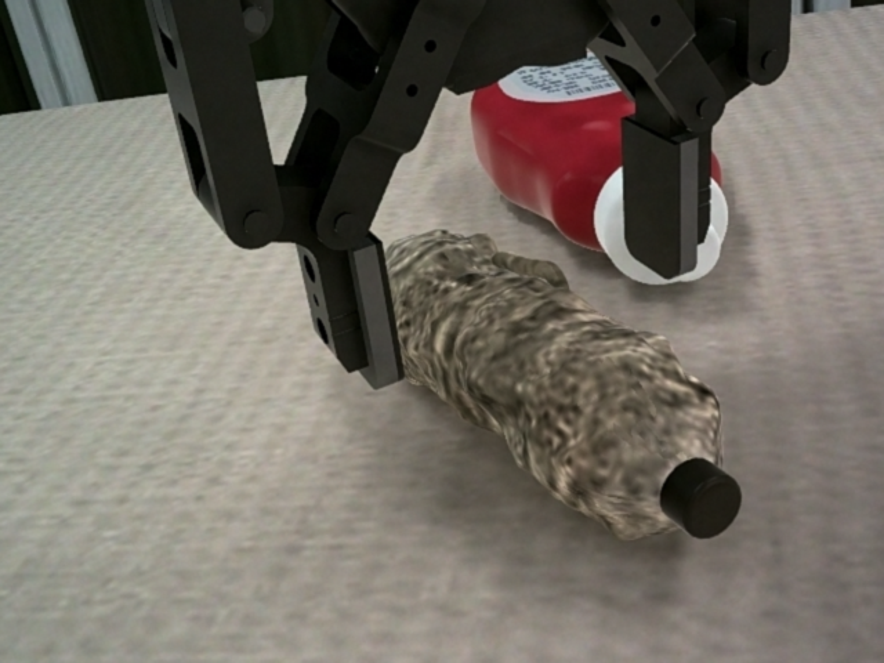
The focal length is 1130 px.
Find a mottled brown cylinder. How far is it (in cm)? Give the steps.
Position in the image: (540, 341)
Opposite edges: (512, 455), (607, 315)
Apparent size = √((607 - 512)² + (455 - 315)²) = 169 px
Real size ≈ 3.9 cm
Depth = focal length · real size / apparent size = 1130 · 3.9 / 169 = 26.1 cm
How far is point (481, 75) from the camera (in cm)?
23.1
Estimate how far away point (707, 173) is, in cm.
27.4
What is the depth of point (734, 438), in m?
0.283
